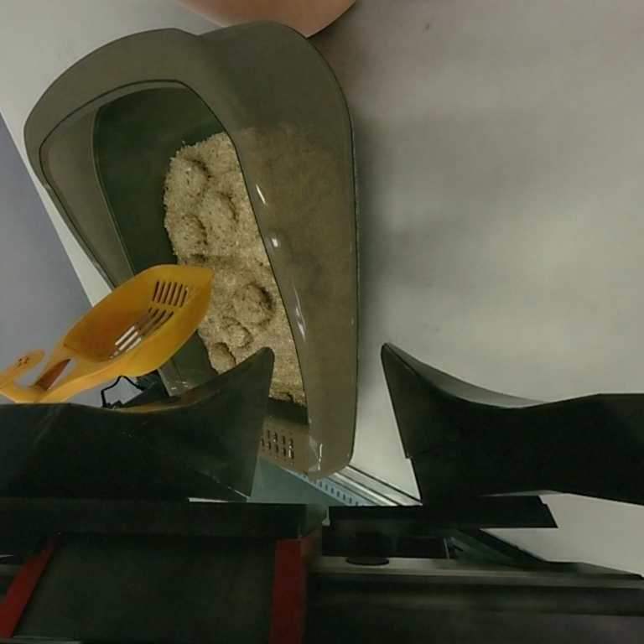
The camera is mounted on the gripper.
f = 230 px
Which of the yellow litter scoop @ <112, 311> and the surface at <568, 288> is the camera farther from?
yellow litter scoop @ <112, 311>
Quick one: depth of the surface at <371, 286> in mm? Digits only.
212
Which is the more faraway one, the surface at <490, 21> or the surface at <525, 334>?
surface at <525, 334>
